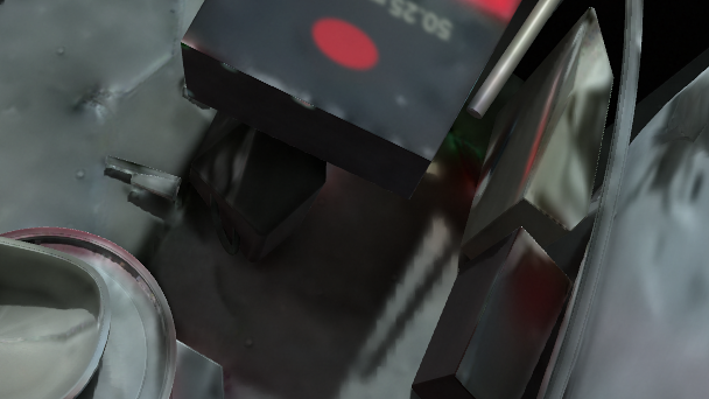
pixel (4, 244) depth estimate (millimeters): 343
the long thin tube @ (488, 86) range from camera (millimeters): 348
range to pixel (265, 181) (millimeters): 403
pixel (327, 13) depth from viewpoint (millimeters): 349
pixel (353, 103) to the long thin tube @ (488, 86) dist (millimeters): 60
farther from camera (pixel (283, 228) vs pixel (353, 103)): pixel (283, 228)
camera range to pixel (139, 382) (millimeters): 375
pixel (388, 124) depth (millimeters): 340
